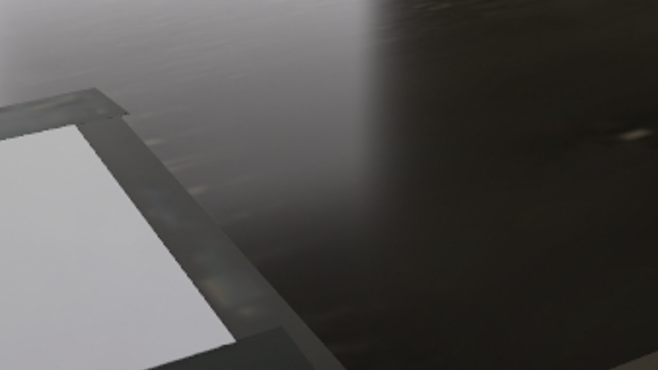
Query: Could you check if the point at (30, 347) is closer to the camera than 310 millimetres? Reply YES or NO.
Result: YES
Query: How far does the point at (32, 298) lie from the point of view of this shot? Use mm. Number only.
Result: 187
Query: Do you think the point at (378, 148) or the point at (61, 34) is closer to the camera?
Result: point at (378, 148)
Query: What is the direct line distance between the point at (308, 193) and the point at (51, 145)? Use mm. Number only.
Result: 59
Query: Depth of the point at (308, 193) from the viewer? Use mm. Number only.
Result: 220
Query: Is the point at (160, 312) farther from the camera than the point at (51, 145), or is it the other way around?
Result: point at (51, 145)
